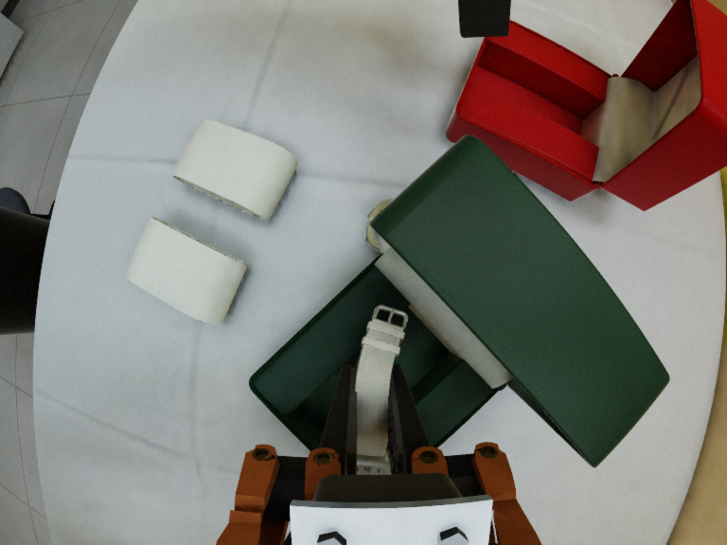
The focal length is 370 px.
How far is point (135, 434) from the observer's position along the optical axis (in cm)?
22.8

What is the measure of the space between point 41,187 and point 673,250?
1728mm

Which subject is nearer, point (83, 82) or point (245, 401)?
point (245, 401)

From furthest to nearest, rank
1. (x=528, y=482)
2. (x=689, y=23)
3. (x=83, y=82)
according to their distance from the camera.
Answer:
(x=83, y=82)
(x=528, y=482)
(x=689, y=23)

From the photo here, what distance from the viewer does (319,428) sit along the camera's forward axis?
0.22 m

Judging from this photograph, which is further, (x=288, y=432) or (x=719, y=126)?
(x=288, y=432)

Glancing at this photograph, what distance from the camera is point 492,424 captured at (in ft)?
0.74

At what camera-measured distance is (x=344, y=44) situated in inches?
9.81

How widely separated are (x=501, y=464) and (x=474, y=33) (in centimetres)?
16.5

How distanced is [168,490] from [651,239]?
0.43 metres

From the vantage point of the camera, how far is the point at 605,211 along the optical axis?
0.24m

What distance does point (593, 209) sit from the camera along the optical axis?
238 millimetres

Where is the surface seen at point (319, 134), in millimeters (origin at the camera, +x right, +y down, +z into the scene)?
(-31, -96, 243)

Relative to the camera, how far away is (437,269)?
0.09 metres

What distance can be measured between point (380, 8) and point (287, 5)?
80 mm

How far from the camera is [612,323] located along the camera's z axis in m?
0.08

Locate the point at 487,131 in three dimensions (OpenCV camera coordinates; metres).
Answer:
(0.075, -0.085, 0.203)
